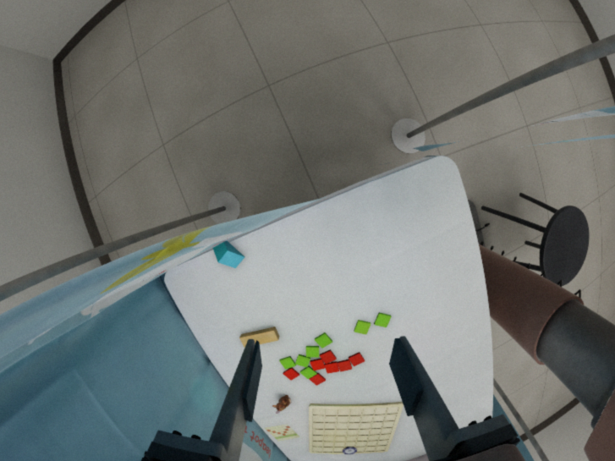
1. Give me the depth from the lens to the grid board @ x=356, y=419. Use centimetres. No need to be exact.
52
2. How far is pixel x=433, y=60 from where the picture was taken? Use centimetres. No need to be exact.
100
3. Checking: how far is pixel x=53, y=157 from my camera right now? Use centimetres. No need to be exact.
104
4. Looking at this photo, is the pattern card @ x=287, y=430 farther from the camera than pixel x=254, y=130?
No.
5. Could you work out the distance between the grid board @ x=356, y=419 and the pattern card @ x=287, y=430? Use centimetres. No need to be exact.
18
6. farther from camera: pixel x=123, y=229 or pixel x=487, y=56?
pixel x=123, y=229
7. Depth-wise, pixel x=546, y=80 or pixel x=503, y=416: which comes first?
pixel x=503, y=416
